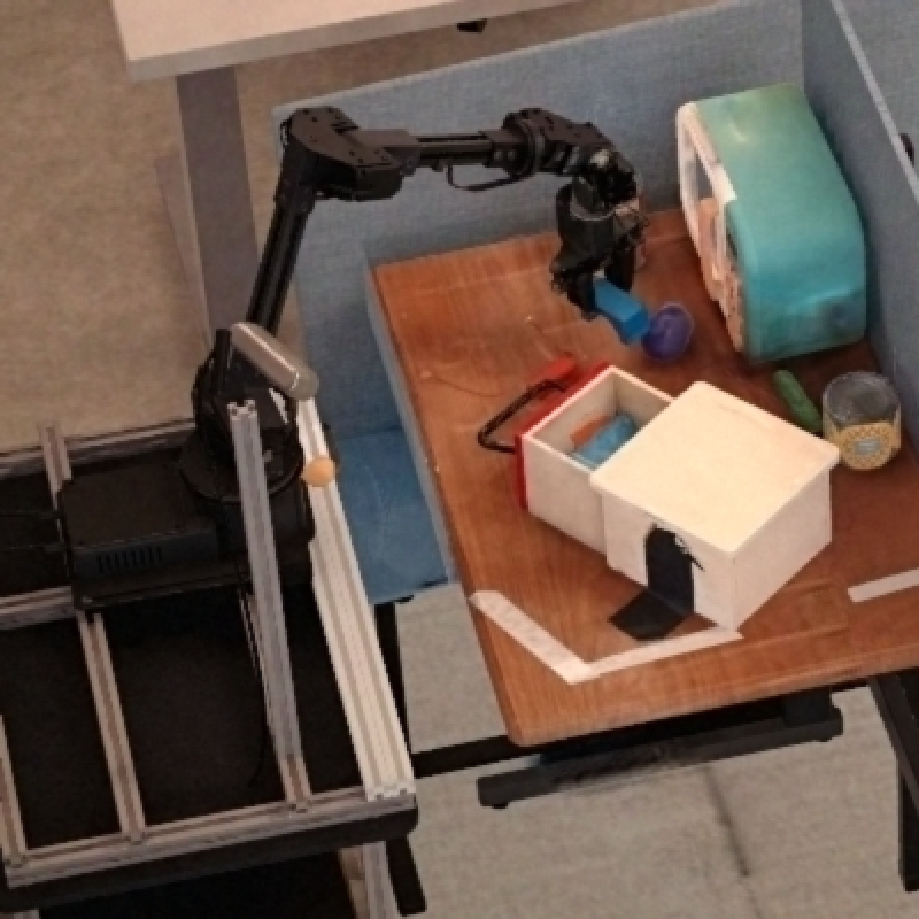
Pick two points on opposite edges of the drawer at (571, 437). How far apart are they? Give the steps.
Actual size ≈ 14.2 cm
Edges: (531, 514), (611, 365)
Size in pixels = √((611 − 531)² + (514 − 365)²) = 169 px
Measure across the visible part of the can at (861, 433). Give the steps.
Actual size ≈ 8.4 cm
Edges: (861, 372), (861, 470)
Size in pixels = 470 − 372 = 98 px
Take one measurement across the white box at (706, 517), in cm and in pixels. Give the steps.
Actual size ≈ 17.4 cm
Edges: (631, 437), (775, 592)
Size in pixels = √((775 − 631)² + (592 − 437)²) = 212 px
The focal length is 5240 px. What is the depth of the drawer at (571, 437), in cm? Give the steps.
Depth = focal length × actual size / size in pixels = 5240 × 14.2 / 169 = 440.3 cm
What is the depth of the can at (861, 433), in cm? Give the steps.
Depth = focal length × actual size / size in pixels = 5240 × 8.4 / 98 = 449.1 cm
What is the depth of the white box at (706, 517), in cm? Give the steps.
Depth = focal length × actual size / size in pixels = 5240 × 17.4 / 212 = 430.1 cm
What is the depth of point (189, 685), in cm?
430.5
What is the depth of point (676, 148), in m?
4.708
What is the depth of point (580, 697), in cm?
424.0
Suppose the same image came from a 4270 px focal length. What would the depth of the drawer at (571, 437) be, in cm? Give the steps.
Depth = focal length × actual size / size in pixels = 4270 × 14.2 / 169 = 358.8 cm
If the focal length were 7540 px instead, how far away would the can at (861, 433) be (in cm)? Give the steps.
Depth = focal length × actual size / size in pixels = 7540 × 8.4 / 98 = 646.3 cm
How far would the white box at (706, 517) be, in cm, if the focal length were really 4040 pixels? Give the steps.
Depth = focal length × actual size / size in pixels = 4040 × 17.4 / 212 = 331.6 cm
